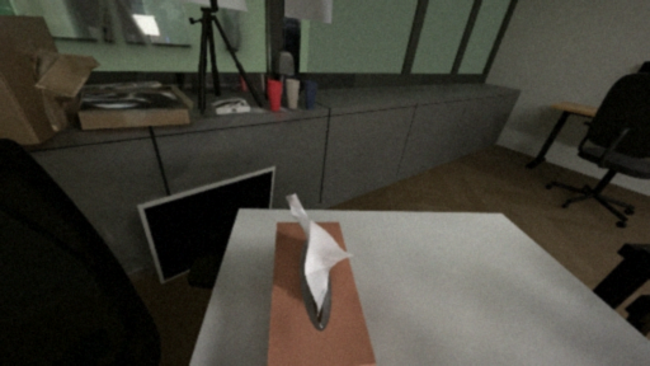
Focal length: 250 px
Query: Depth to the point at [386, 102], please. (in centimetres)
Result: 173.4
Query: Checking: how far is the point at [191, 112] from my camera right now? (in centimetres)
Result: 112.3
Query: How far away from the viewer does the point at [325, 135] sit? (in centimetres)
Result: 150.6
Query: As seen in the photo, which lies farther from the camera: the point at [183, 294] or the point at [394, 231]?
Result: point at [183, 294]
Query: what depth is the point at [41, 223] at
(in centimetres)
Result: 32.6
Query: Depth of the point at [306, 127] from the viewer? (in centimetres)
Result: 139.2
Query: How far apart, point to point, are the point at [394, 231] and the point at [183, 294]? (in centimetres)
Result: 108.6
